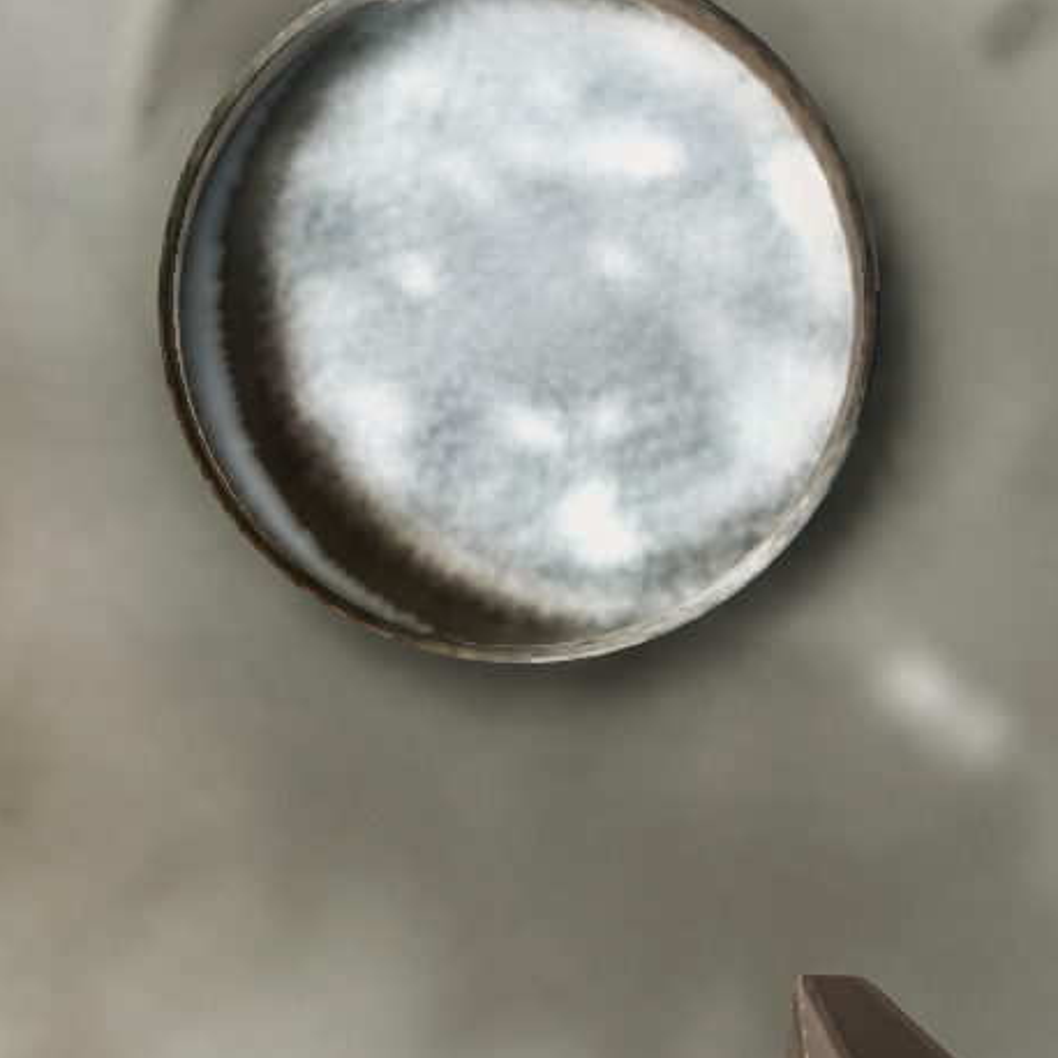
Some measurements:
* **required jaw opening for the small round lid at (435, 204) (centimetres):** 9.5
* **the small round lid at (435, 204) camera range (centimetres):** 34.2
